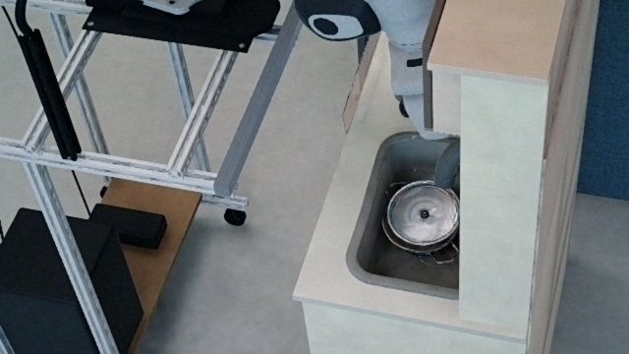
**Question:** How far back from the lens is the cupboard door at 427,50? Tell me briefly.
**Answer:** The cupboard door at 427,50 appears at a camera distance of 116cm.

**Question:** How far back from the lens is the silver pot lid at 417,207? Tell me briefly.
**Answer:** The silver pot lid at 417,207 appears at a camera distance of 162cm.

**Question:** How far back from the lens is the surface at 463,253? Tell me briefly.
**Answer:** The surface at 463,253 appears at a camera distance of 137cm.

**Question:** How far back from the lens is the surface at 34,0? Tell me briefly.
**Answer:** The surface at 34,0 appears at a camera distance of 182cm.

